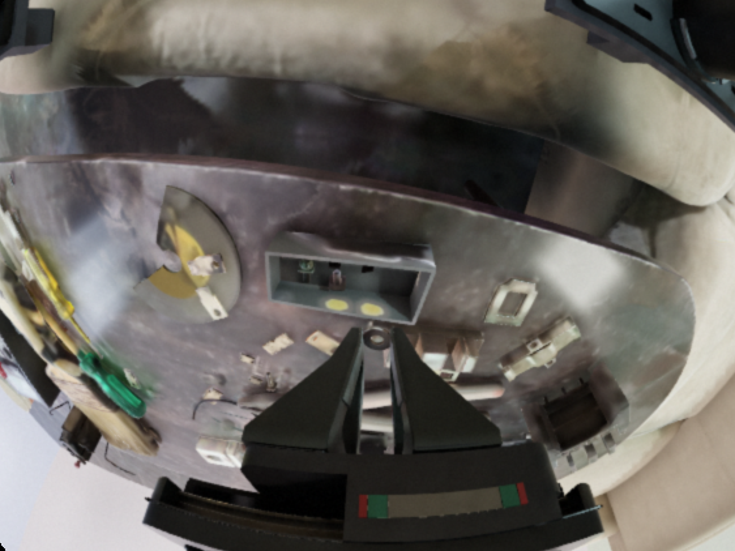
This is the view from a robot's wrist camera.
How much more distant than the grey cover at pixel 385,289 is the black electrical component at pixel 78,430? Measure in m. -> 0.080 metres
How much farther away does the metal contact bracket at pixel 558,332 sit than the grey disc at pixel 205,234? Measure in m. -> 0.031 metres
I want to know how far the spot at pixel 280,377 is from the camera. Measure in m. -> 0.237 metres
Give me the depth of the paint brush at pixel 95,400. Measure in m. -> 0.245 metres
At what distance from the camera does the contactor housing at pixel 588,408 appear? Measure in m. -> 0.225 metres
